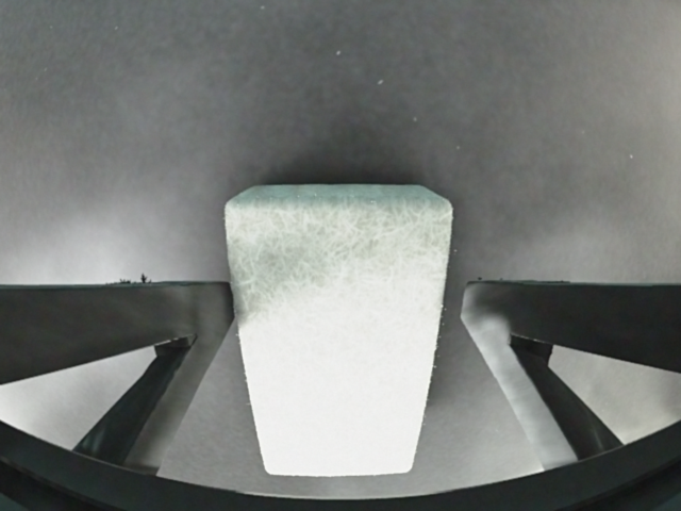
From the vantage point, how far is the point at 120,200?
0.109 m

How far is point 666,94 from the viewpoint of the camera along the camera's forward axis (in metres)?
0.096

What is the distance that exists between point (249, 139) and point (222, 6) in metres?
0.049

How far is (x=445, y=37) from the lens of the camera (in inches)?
3.74

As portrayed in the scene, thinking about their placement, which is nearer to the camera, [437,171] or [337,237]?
[337,237]

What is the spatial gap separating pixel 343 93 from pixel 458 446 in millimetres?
172

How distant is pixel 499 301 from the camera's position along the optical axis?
0.074m

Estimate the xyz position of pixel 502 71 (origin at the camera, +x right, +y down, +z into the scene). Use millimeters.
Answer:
(56, -63, 98)

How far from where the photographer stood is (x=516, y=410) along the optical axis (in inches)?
2.52

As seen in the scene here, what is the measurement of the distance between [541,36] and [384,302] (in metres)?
0.111

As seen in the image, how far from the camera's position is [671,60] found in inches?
3.56

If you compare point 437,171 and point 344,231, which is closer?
point 344,231

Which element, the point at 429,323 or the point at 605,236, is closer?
the point at 429,323

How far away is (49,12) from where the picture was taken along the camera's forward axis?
81 mm

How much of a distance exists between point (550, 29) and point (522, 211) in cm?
7.2

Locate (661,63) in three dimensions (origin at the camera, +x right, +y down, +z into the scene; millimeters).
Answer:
(148, -89, 92)

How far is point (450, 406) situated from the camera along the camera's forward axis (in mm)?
144

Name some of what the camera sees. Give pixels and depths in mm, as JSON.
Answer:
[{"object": "white sponge", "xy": [352, 379], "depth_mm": 98}]
